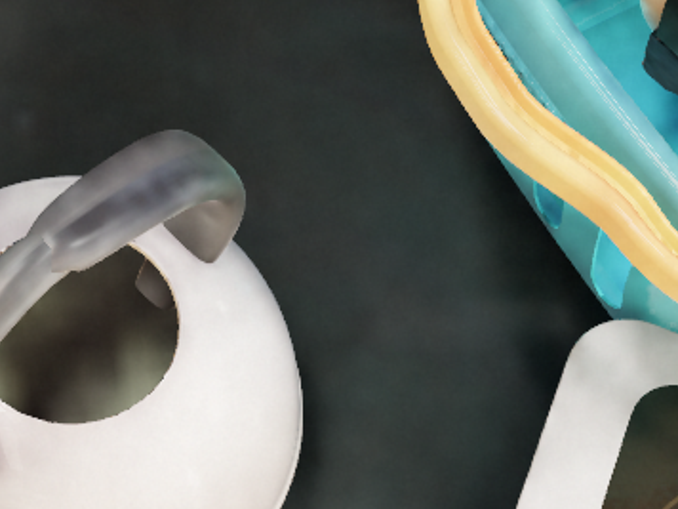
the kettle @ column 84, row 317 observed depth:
51.0 centimetres
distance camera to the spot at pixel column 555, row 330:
52.9 centimetres
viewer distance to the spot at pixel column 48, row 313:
50.9 centimetres
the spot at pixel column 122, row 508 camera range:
43.2 centimetres
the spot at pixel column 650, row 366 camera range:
49.0 centimetres
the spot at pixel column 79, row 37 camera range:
55.3 centimetres
